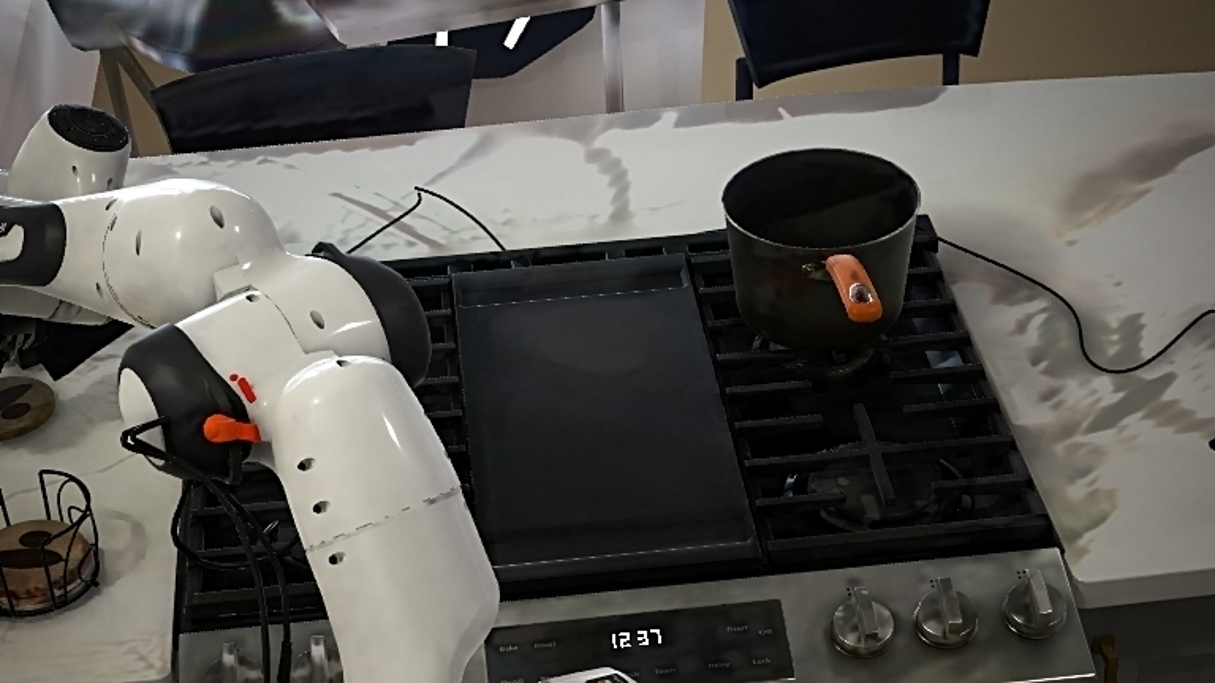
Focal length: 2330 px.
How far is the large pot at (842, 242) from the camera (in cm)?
221.4
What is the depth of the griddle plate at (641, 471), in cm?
216.8
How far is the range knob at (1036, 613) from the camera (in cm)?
192.3
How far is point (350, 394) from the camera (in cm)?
147.9
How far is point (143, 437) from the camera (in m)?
1.536
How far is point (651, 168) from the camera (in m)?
2.632
